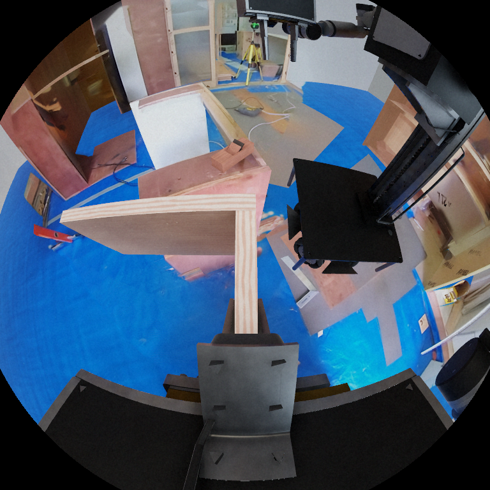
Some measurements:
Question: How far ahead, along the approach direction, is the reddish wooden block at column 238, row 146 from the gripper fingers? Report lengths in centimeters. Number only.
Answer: 29.4

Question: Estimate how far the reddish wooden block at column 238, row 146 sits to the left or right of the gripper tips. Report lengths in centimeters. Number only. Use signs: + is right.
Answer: -1.5

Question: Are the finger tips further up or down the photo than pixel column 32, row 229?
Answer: down

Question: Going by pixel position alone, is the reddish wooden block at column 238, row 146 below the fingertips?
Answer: no

